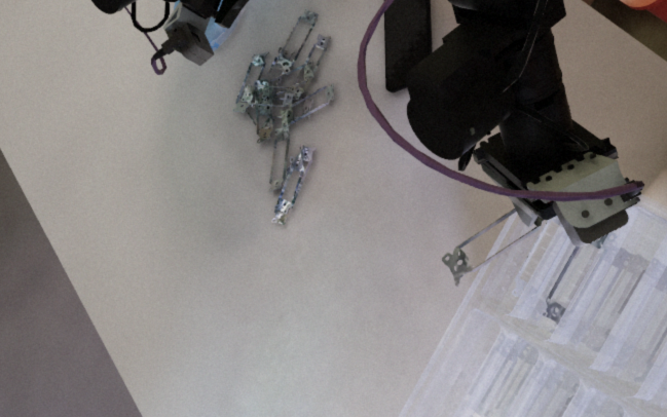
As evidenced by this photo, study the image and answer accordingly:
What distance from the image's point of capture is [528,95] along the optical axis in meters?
0.888

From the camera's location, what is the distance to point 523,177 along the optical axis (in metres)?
0.918

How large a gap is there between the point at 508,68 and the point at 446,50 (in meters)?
0.053

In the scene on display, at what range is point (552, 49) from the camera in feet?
2.902

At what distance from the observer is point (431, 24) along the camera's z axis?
1.604m

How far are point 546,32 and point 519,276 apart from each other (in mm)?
345

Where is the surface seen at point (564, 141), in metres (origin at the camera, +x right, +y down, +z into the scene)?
(0.182, -0.053, 0.920)

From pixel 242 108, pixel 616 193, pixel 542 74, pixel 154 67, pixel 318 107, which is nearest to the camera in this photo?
pixel 616 193

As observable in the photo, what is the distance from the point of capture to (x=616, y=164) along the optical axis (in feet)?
2.871

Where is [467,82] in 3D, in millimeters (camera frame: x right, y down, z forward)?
(97, -91, 844)

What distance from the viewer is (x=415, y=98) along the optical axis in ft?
2.808

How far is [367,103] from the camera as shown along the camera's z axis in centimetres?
84.0

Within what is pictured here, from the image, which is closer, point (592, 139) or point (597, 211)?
point (597, 211)

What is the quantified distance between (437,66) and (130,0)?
2.260 ft

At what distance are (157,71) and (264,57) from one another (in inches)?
15.13

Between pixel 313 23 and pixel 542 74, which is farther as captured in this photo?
pixel 313 23

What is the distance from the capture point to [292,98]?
1733 millimetres
